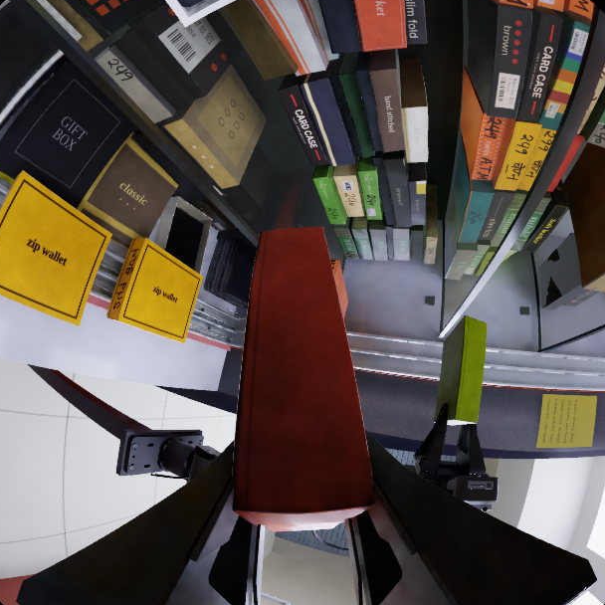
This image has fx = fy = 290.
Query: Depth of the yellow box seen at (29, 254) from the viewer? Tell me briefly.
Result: Approximately 0.179 metres.
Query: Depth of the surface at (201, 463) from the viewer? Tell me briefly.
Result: Approximately 0.375 metres.
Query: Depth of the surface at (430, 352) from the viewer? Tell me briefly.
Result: Approximately 0.482 metres.
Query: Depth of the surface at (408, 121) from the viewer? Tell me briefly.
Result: Approximately 0.242 metres.
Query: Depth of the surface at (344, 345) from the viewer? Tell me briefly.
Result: Approximately 0.079 metres.
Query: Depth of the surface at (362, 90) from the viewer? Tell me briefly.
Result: Approximately 0.216 metres.
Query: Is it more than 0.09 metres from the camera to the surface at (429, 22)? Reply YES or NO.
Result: YES.
